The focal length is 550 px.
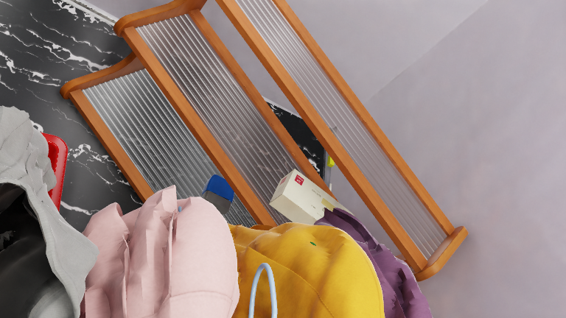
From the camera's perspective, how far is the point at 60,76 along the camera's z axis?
0.83m

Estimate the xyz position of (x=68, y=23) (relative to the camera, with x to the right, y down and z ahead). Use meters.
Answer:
(-0.343, -0.218, 0.887)

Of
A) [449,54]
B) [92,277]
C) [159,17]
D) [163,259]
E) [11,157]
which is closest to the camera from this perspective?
[11,157]

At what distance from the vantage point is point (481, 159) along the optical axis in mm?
746

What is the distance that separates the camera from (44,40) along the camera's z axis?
84.8 centimetres

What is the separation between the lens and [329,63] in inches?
28.60

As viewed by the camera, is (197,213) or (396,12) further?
(396,12)

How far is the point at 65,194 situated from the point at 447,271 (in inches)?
20.40

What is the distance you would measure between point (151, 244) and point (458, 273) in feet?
1.62

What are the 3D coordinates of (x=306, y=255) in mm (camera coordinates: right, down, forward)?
(17, 69, 400)

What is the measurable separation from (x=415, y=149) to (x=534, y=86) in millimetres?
218

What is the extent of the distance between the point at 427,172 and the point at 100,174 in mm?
481

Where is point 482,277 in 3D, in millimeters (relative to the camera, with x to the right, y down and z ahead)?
(240, 142, 666)

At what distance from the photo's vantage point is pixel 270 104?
1.06m

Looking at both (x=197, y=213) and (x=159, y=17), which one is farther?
(x=159, y=17)

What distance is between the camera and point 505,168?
703 millimetres

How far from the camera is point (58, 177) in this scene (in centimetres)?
67.4

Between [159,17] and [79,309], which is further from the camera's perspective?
[159,17]

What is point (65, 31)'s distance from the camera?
2.877ft

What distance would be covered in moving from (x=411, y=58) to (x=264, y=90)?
29.2cm

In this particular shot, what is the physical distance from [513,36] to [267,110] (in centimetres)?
36.8

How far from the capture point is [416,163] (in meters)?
0.87

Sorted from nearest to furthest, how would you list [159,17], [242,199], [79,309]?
1. [79,309]
2. [242,199]
3. [159,17]
